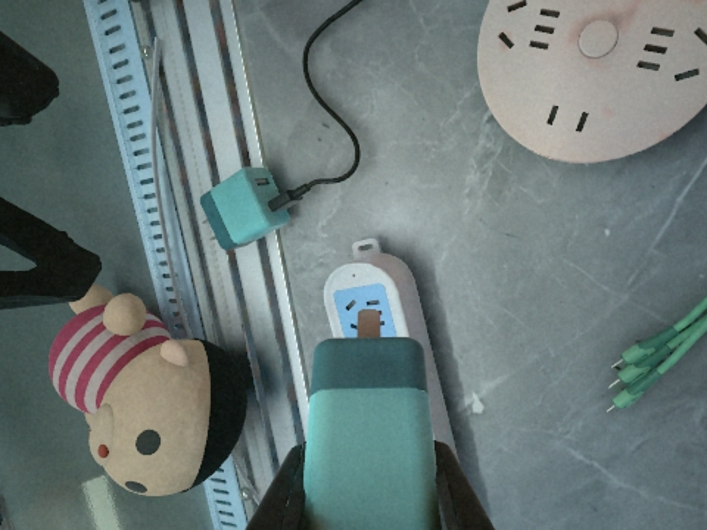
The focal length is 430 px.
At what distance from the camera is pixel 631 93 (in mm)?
168

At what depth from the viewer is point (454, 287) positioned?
0.251 m

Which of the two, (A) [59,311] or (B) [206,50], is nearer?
(B) [206,50]

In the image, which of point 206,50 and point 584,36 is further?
point 206,50

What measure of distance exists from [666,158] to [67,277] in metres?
0.246

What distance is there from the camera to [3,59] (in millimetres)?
87

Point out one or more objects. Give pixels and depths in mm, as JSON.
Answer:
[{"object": "teal plug", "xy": [351, 457], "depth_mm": 81}, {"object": "plush cartoon doll", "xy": [181, 404], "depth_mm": 274}]

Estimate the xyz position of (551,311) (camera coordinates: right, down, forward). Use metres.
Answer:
(0.110, 0.026, 0.228)

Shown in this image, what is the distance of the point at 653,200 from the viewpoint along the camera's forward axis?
19.7 centimetres

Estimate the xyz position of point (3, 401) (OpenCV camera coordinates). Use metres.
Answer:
(-0.397, 0.156, 0.517)

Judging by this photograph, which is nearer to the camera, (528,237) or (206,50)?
(528,237)

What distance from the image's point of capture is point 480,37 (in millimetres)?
189

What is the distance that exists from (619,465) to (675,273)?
0.372 ft

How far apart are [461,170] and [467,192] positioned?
13mm

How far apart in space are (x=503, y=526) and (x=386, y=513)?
248 mm

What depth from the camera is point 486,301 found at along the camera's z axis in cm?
24.3

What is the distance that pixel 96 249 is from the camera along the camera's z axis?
391 millimetres

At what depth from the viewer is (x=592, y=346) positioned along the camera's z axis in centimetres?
22.3
